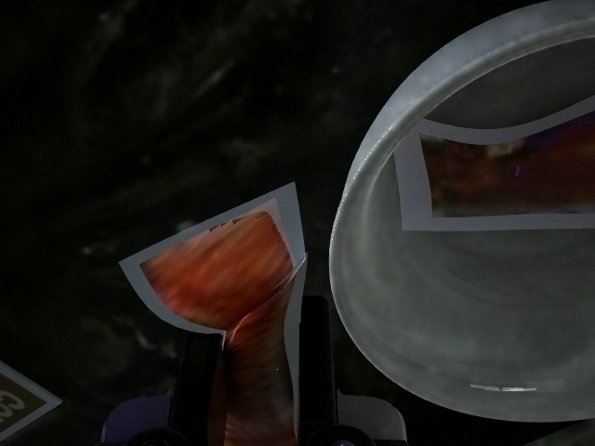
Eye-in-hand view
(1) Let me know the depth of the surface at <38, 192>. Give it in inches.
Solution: 8.3 inches
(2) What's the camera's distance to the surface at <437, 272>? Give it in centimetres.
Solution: 20.8 centimetres
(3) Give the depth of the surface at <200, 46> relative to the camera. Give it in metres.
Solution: 0.182 metres
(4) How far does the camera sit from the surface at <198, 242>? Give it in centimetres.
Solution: 12.8 centimetres
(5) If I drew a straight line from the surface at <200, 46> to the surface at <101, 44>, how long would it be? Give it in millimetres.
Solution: 27 millimetres
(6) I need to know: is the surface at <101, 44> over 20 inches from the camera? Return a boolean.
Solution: False
